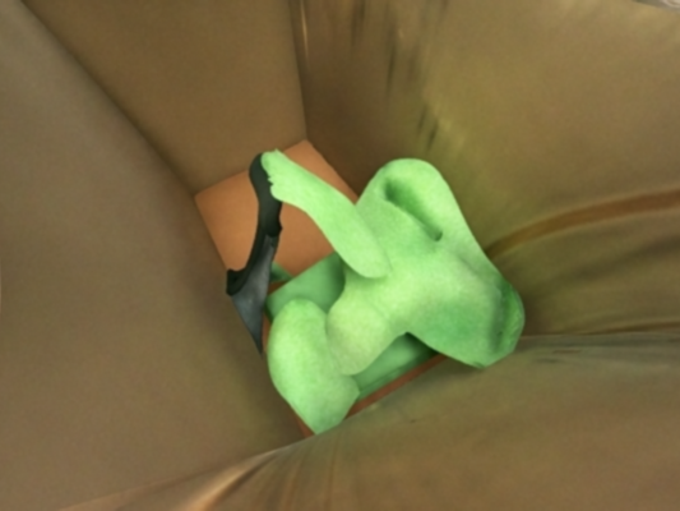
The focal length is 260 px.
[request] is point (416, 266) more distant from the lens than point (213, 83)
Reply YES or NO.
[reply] NO
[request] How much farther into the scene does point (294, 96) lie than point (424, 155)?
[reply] Along the optical axis, point (294, 96) is offset behind point (424, 155) by 8.3 cm.
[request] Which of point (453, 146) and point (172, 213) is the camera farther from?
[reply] Comparing point (172, 213) and point (453, 146), the more distant object is point (172, 213).
